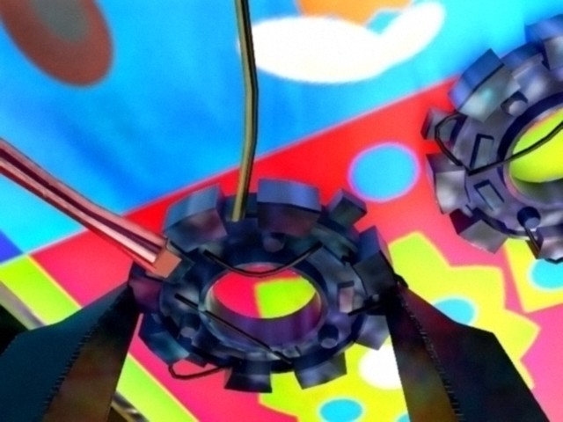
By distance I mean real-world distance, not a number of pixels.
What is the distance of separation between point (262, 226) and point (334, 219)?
17 mm

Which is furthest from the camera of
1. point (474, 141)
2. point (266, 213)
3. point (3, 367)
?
point (474, 141)

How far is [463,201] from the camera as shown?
0.133 metres

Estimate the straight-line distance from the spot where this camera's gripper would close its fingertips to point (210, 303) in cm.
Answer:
1.4

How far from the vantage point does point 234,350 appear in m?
0.139

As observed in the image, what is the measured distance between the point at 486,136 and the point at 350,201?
0.039 m

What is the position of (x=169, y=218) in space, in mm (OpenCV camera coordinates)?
(-24, 2, 114)

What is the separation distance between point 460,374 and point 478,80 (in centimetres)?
6.4

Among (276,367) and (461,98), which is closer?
(461,98)

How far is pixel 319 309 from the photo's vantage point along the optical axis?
128mm

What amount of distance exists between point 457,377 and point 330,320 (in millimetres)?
54

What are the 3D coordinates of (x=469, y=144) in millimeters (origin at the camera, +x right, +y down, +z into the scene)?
(45, -16, 129)

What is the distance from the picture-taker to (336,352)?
0.140 m

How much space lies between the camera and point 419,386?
9.6 centimetres

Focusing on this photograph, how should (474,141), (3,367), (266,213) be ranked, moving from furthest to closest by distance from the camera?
(474,141) → (266,213) → (3,367)

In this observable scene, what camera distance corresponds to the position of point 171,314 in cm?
13.4

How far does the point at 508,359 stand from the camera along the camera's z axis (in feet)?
0.289

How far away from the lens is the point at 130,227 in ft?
0.366

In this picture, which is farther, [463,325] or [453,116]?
[453,116]

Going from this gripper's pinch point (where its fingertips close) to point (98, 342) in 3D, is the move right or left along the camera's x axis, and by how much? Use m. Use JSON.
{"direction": "left", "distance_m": 0.029}

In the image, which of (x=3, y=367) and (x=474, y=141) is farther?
(x=474, y=141)

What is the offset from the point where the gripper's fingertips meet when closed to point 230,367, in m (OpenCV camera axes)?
(-0.009, 0.023, 0.010)

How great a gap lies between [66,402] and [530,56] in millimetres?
112

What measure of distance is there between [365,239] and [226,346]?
47mm

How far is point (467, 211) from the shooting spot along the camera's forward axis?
0.456 ft

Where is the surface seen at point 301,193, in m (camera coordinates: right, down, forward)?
(0.004, -0.004, 0.112)

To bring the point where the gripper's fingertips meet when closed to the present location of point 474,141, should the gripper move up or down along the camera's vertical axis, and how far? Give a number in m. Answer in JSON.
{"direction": "up", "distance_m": 0.035}
